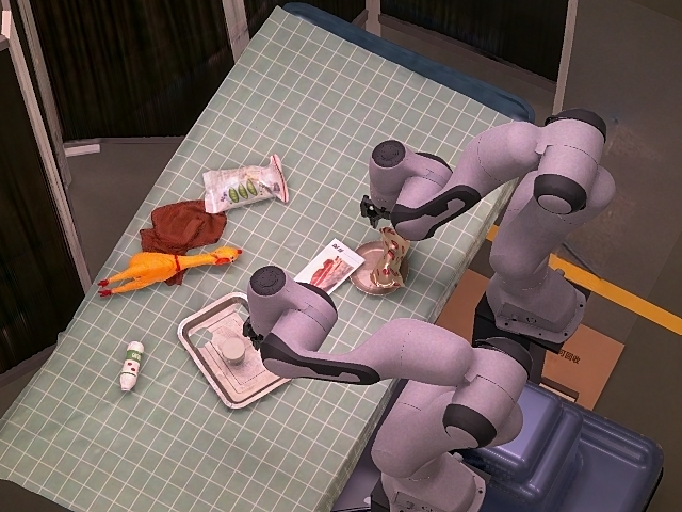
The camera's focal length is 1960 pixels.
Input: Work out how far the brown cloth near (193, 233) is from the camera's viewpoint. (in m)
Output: 4.49
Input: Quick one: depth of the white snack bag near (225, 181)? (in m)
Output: 4.53
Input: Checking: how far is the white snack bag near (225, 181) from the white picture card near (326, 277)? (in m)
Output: 0.33
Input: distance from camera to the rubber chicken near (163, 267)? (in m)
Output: 4.40
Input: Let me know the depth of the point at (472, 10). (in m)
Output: 5.21
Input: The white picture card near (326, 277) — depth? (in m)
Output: 4.44
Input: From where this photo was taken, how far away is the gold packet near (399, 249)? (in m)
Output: 4.41
